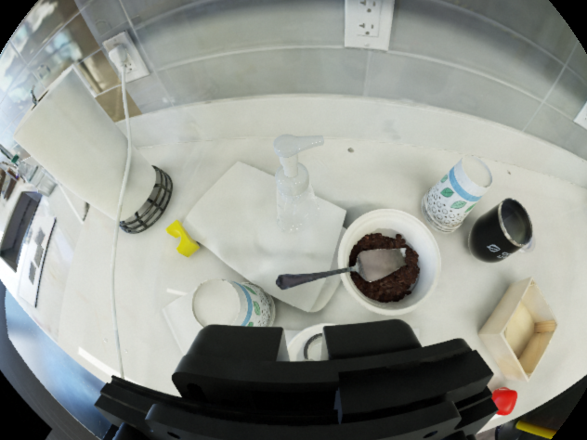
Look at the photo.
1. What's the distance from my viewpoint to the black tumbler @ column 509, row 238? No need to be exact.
About 0.23 metres from the camera.
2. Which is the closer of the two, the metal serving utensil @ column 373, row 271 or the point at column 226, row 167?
The nearer one is the metal serving utensil @ column 373, row 271.
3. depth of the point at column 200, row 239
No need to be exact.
It's about 0.39 metres away.
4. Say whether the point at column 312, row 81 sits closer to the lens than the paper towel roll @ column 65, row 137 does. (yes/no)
No
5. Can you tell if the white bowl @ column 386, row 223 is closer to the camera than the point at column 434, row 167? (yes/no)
Yes
